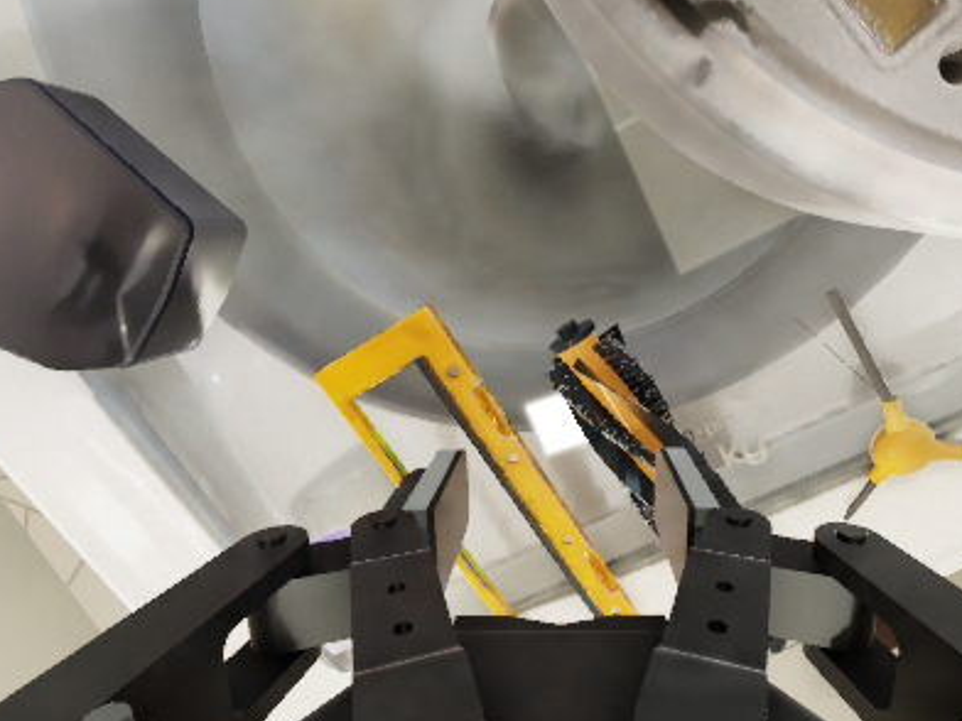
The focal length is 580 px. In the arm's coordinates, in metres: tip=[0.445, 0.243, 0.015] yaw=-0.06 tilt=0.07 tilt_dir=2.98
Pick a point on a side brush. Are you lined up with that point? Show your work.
Side brush: at (901, 432)
Going straight down, the gripper lands at: (575, 406)
Gap right in the image ≈ 0.138 m
Gap up in the image ≈ -0.018 m
Image right, in the arm's axes = (cos(yaw), sin(yaw)) = (cos(-0.06), sin(-0.06)) = (0.998, -0.060)
Image up, in the arm's axes = (-sin(yaw), cos(yaw)) = (0.060, 0.998)
Move = gap right * image right + gap up * image up = 0.138 * (0.998, -0.060) + (-0.018) * (0.060, 0.998) = (0.137, -0.026) m
New position = tip + move = (0.445, 0.243) + (0.137, -0.026) = (0.582, 0.217) m
Length of the move = sqrt(0.137^2 + (-0.026)^2) = 0.139 m
Lined up (within 0.02 m)? 0.139 >= 0.02, so no
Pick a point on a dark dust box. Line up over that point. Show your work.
Dark dust box: at (15, 185)
Going straight down, the gripper lands at: (575, 406)
Gap right in the image ≈ -0.194 m
Gap up in the image ≈ 0.083 m
Image right, in the arm's axes = (cos(yaw), sin(yaw)) = (cos(-0.06), sin(-0.06)) = (0.998, -0.060)
Image up, in the arm's axes = (-sin(yaw), cos(yaw)) = (0.060, 0.998)
Move = gap right * image right + gap up * image up = -0.194 * (0.998, -0.060) + 0.083 * (0.060, 0.998) = (-0.189, 0.094) m
New position = tip + move = (0.445, 0.243) + (-0.189, 0.094) = (0.256, 0.337) m
Length of the move = sqrt((-0.189)^2 + 0.094^2) = 0.211 m
Already lined up (within 0.02 m)? 0.211 >= 0.02, so no
